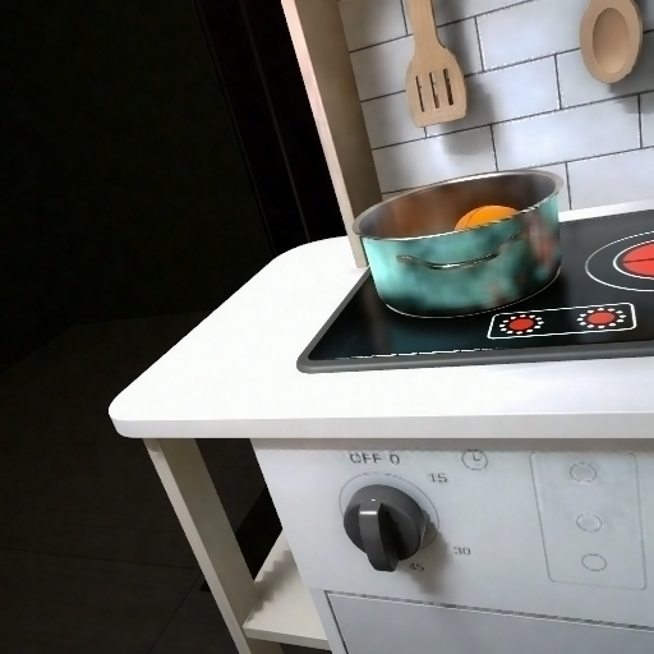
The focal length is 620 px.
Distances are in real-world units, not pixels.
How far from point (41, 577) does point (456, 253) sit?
111.4 cm

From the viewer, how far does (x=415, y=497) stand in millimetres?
303

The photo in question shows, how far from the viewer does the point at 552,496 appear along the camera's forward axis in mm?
274

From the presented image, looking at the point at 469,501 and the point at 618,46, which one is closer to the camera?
the point at 469,501

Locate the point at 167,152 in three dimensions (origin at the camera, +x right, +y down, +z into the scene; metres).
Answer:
(-0.521, -0.571, 2.021)

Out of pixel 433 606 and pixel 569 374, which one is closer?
pixel 569 374

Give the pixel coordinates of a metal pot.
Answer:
(429,266)

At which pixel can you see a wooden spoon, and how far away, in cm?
(616, 31), 38.4 cm

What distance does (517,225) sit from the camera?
12.34 inches

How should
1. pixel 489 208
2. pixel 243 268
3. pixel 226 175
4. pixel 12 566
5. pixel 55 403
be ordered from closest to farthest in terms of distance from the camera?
pixel 489 208
pixel 12 566
pixel 55 403
pixel 226 175
pixel 243 268

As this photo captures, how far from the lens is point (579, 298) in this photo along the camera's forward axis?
321 millimetres

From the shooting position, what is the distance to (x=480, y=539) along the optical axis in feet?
0.987

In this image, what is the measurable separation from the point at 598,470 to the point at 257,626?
0.275 metres

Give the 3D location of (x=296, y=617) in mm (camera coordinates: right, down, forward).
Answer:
(-21, 200, 425)

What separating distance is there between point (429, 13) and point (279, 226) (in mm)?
959

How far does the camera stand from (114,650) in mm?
924

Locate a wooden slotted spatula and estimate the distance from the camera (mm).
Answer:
(425, 33), 416 mm

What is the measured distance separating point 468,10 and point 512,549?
355 mm

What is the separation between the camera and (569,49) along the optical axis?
420mm

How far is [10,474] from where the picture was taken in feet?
4.972
